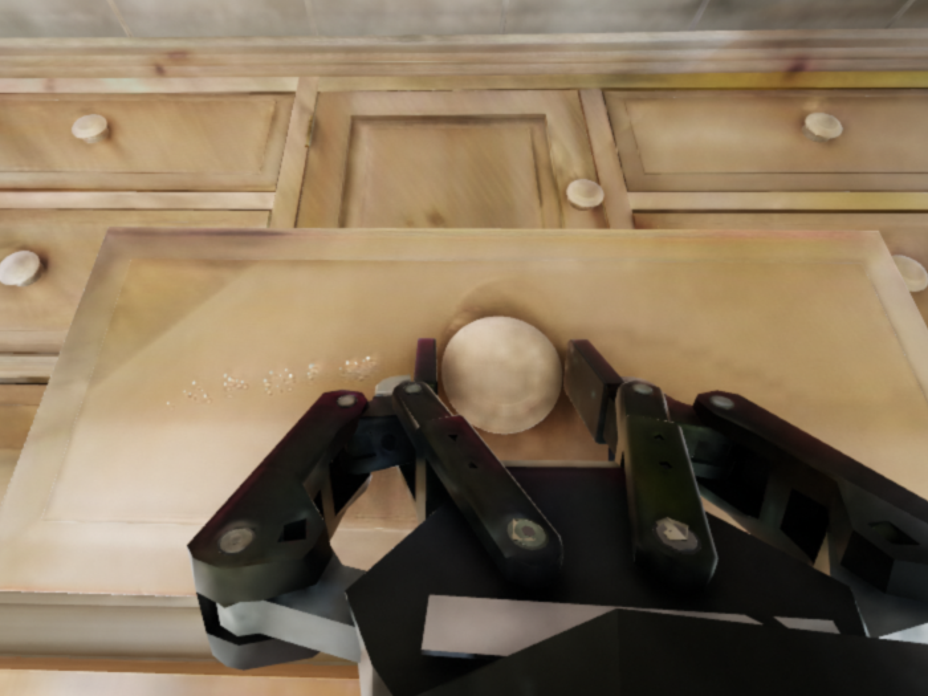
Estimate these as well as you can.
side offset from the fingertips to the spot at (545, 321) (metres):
right by 0.023
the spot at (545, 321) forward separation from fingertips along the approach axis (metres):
0.022
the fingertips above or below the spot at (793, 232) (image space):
below
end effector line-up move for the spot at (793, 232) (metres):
right by 0.150 and up by 0.039
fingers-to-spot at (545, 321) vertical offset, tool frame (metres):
up by 0.007
